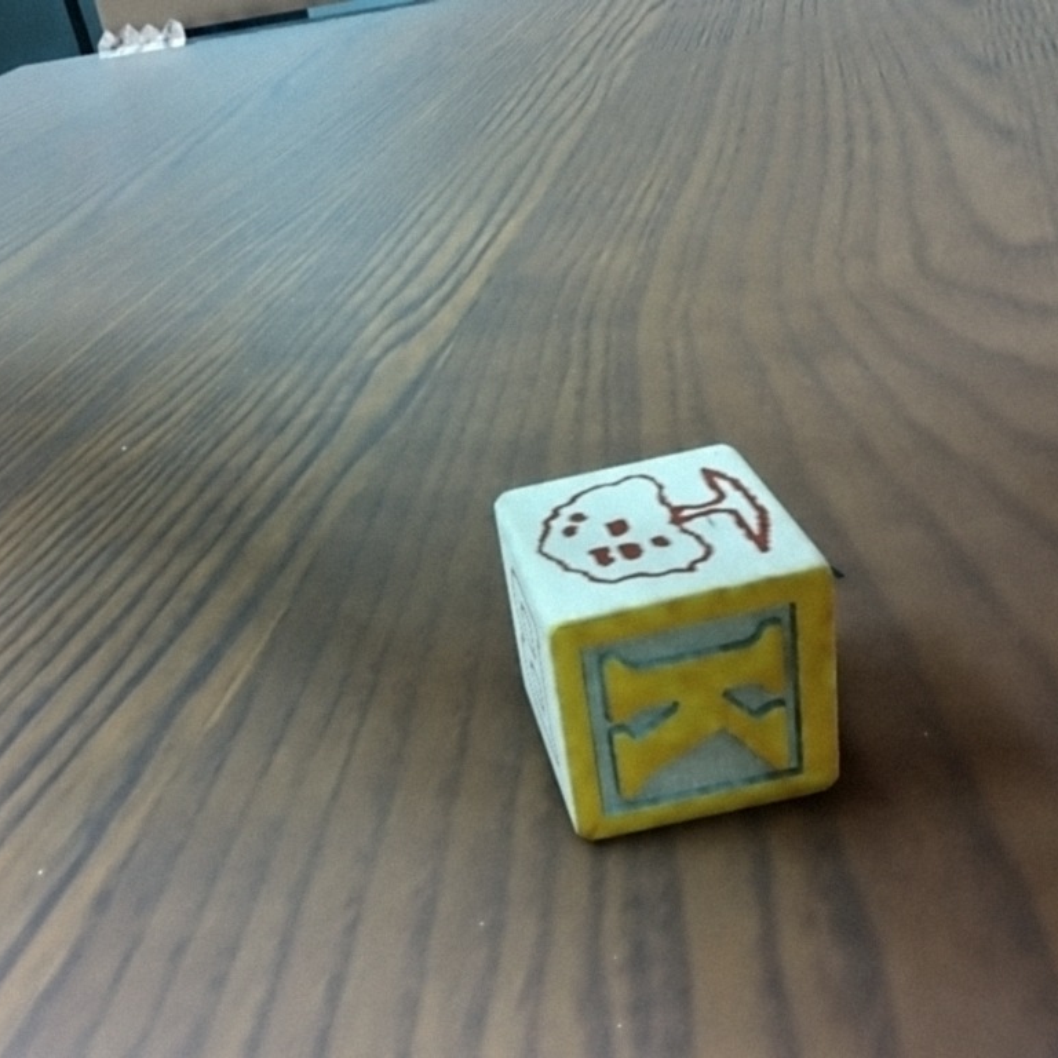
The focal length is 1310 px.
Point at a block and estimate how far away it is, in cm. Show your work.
Location: (685, 678)
Edges: (642, 461), (718, 814)
Size in pixels = √((718 - 642)² + (814 - 461)²) = 361 px
True size ≈ 4.1 cm
Distance from the camera = focal length · true size / size in pixels = 1310 · 4.1 / 361 = 14.9 cm
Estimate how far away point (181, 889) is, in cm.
15.3
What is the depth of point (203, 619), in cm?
20.5
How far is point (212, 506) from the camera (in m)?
0.24
